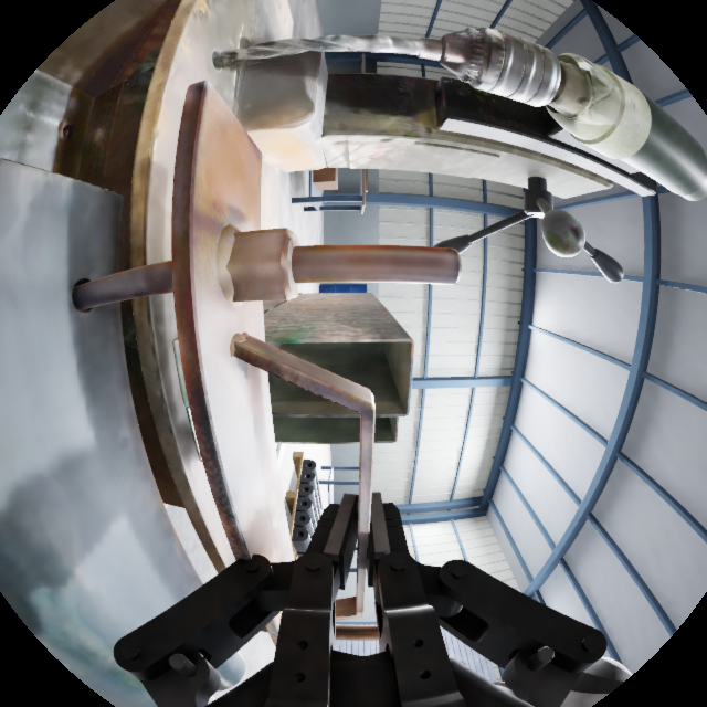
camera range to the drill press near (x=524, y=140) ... 18.6 centimeters.
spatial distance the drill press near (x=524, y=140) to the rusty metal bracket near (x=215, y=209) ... 27.6 centimeters.
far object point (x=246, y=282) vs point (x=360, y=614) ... Point (x=360, y=614).
